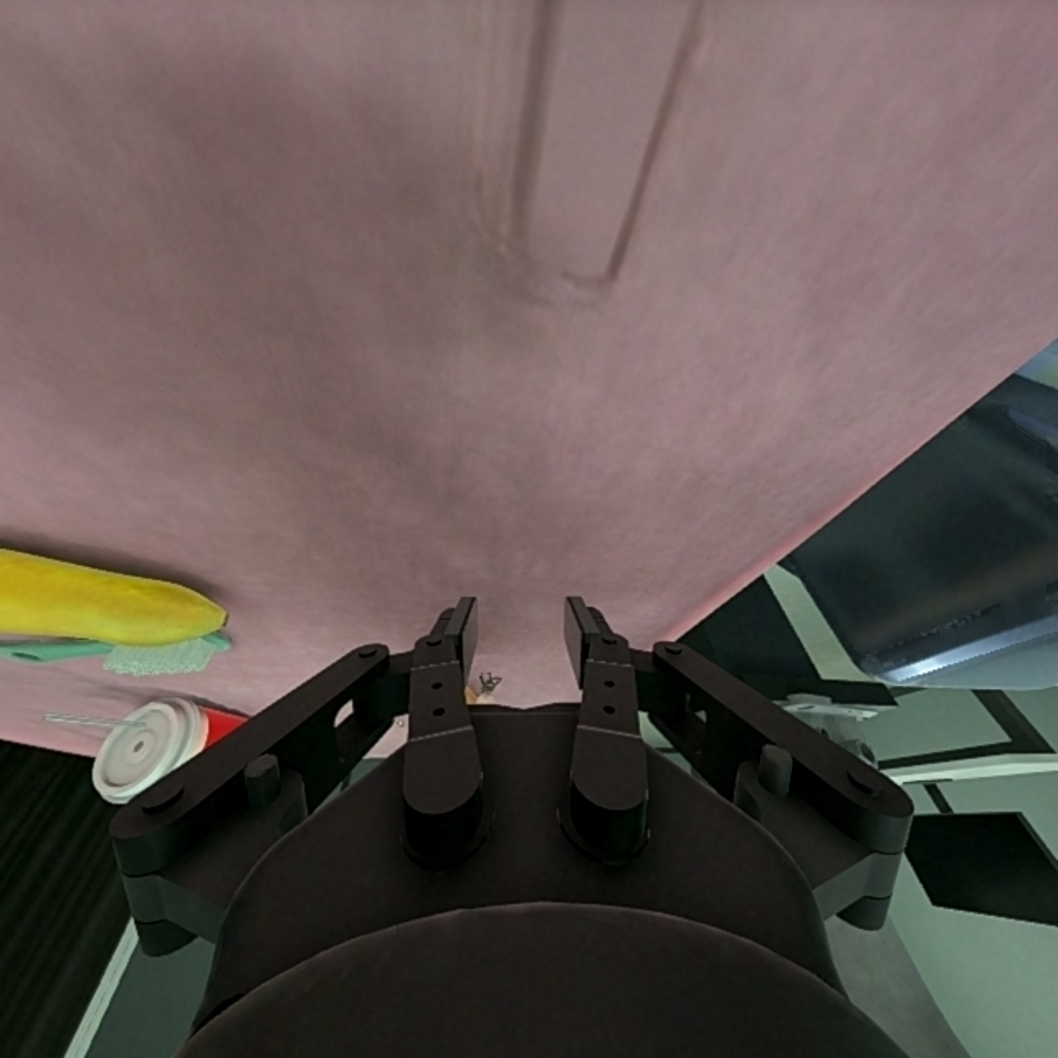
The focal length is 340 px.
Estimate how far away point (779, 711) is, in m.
0.08
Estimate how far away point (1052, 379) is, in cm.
26.8
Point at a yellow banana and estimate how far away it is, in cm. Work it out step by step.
Location: (70, 604)
Edges: (108, 642), (115, 573)
Size in the image = sqrt((115 - 108)**2 + (642 - 573)**2) = 69 px
Physical size ~ 3.4 cm
Distance = focal length * physical size / size in the image = 340 * 3.4 / 69 = 16.8 cm
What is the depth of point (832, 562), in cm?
34.8
